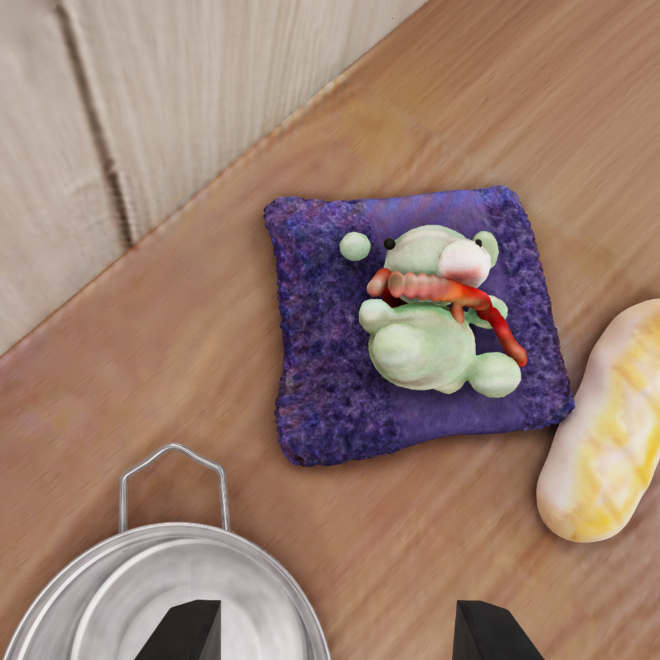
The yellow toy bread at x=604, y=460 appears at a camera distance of 17.4 cm.
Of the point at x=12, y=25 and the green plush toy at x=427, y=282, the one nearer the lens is the point at x=12, y=25.
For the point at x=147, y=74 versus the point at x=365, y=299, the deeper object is the point at x=365, y=299.
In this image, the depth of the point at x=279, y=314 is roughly 21.2 cm.
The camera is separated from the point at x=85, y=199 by 18.0 cm.
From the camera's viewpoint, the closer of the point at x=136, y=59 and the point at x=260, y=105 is the point at x=136, y=59.
